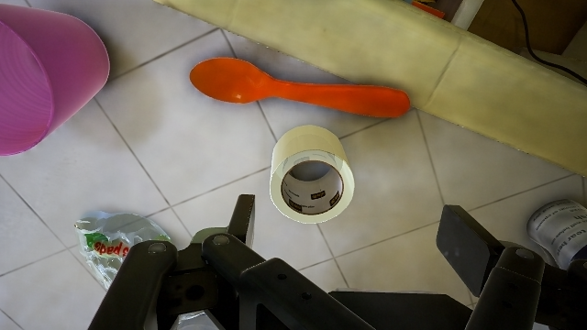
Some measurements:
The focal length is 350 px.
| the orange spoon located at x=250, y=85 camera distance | 25.0 cm |
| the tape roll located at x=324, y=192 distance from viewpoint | 26.7 cm |
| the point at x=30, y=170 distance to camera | 28.0 cm |
